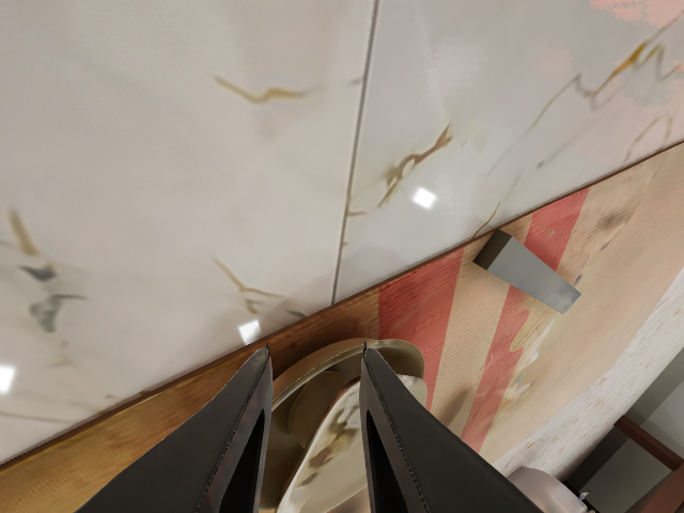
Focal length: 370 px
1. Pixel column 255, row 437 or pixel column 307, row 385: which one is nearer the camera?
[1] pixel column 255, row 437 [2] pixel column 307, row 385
[1] pixel column 255, row 437
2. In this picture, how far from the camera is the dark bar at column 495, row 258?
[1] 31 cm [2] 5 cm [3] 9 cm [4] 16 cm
[1] 31 cm
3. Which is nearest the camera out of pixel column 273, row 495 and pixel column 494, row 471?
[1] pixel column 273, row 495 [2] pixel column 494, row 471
[2] pixel column 494, row 471
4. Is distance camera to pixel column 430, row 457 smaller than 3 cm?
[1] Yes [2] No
[2] No
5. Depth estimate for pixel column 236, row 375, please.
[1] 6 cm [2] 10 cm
[2] 10 cm
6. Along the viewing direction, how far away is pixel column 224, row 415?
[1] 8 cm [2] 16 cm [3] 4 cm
[1] 8 cm
